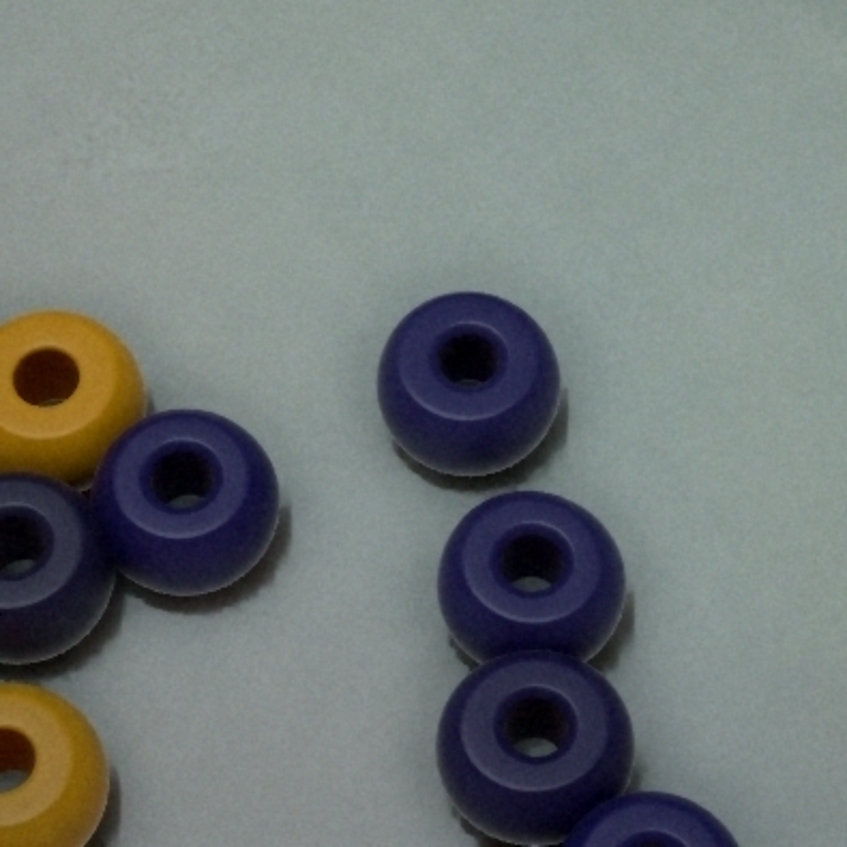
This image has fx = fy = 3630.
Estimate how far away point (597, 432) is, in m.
0.609
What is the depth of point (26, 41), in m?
0.645
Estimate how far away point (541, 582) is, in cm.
59.6
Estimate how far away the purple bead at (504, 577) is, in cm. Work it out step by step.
Actual size ≈ 3.0 cm
Opposite edges: (437, 579), (625, 575)
Apparent size = sqrt((625 - 437)^2 + (579 - 575)^2) = 188 px
Depth = focal length * actual size / apparent size = 3630 * 3.0 / 188 = 57.9 cm
